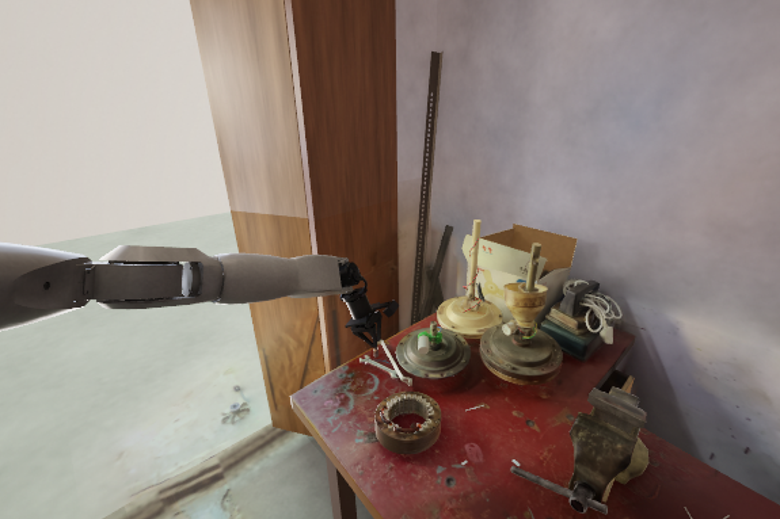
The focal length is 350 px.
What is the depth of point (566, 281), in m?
1.177
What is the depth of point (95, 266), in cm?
53.8
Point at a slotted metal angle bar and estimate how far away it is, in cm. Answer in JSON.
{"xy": [434, 69], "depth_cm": 152.0}
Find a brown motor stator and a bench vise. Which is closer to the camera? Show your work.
Brown motor stator: pixel (418, 442), depth: about 71.3 cm
Bench vise: pixel (621, 461), depth: about 58.0 cm
Compare the depths: 58.0 < 71.3
Closer: bench vise
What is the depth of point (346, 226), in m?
1.344
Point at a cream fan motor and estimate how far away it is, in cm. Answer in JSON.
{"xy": [461, 313], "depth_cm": 109.5}
